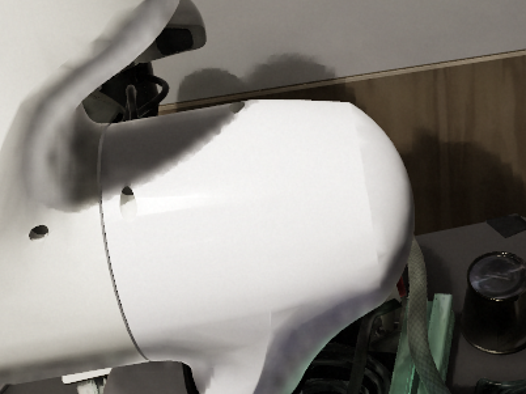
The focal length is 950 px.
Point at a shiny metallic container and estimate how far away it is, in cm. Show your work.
Pixel: (504, 306)
Edge pixels: (499, 251), (499, 354)
Size in pixels = 354 - 251 = 103 px
Actual size ≈ 9.1 cm
Distance from the camera = focal length × actual size / size in pixels = 950 × 9.1 / 103 = 83.9 cm
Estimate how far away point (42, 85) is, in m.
0.328
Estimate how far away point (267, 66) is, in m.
1.203
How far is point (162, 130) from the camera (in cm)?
40.4
